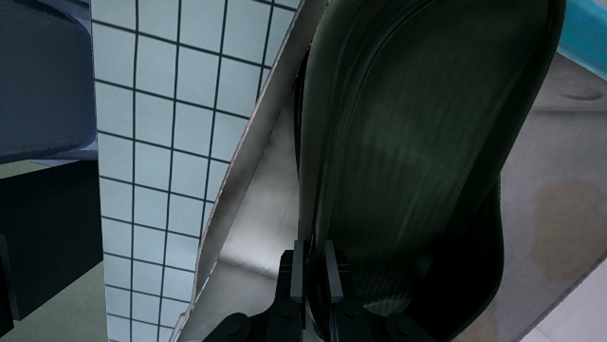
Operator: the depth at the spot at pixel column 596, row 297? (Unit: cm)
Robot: I'd estimate 22.3 cm.
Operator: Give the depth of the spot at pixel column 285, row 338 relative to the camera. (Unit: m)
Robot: 0.075 m.
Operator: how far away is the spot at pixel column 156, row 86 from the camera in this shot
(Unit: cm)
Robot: The camera is 20.0 cm from the spot at pixel column 156, row 86.
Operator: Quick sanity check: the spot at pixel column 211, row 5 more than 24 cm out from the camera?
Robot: No.
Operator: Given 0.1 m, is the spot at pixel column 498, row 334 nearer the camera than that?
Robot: No.
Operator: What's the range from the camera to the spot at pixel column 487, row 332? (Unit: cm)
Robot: Approximately 15.7 cm.
